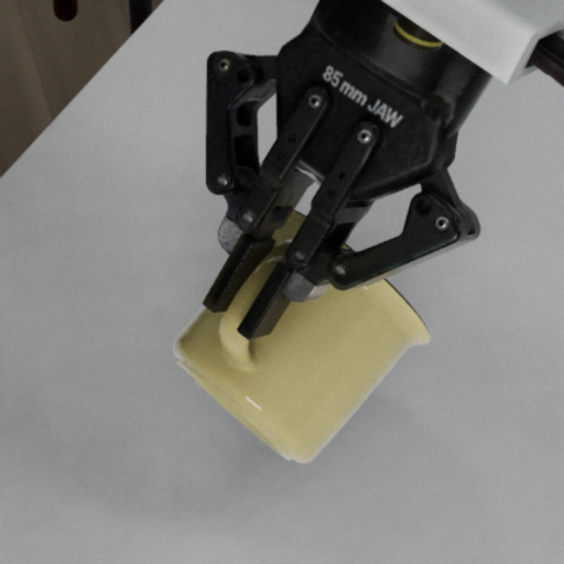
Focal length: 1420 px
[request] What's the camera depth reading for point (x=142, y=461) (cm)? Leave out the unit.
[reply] 72.2
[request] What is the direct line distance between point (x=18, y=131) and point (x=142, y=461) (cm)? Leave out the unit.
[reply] 121.4
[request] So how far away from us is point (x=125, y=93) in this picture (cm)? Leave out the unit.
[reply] 88.2
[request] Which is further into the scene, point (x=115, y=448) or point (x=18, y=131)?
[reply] point (x=18, y=131)
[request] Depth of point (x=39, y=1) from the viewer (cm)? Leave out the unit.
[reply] 202.9
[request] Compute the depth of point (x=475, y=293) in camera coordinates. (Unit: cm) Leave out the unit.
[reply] 79.9
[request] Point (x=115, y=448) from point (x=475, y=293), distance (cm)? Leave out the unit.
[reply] 22.2
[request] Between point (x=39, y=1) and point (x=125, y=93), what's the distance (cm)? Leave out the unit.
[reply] 120.7
